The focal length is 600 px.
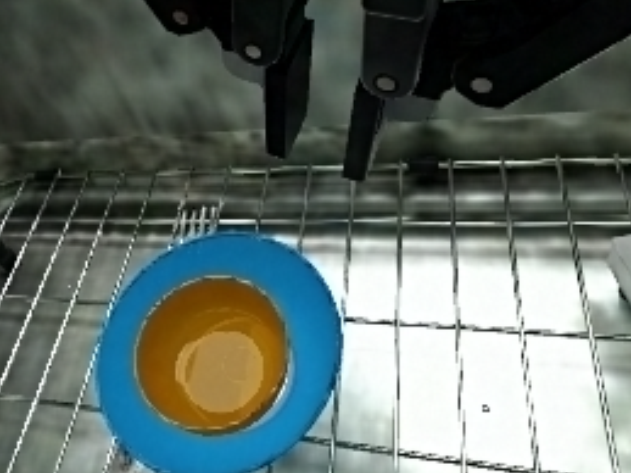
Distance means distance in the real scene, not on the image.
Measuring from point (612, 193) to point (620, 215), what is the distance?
0.044ft

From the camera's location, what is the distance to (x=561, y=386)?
1.061 ft

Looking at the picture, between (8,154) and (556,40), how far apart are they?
0.431m

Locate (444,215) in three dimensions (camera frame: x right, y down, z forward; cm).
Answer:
(7.3, -1.5, 38.2)

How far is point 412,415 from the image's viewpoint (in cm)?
32.6

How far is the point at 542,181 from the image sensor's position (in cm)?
37.7

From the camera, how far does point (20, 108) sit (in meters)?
0.394

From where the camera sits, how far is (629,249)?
29.8 cm

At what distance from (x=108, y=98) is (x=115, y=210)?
3.46 inches

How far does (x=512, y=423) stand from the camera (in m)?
0.318

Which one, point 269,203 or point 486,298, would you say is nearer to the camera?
point 486,298

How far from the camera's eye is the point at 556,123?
0.363m

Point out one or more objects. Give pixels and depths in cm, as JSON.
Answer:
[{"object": "fork", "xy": [130, 471], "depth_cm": 29.1}]

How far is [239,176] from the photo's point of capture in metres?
0.412

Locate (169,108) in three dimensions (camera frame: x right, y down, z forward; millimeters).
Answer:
(-96, -84, 381)

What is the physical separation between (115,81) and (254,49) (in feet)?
0.853
